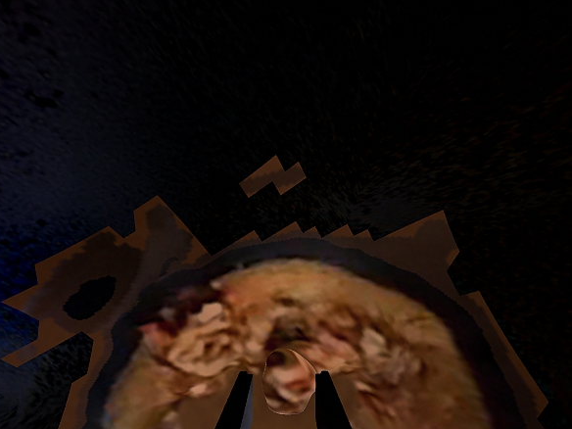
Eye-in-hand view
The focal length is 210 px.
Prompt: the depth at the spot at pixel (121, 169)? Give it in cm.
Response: 8.4

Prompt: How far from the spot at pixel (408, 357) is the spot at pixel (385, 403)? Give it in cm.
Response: 2.6

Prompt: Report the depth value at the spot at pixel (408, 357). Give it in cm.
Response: 10.3

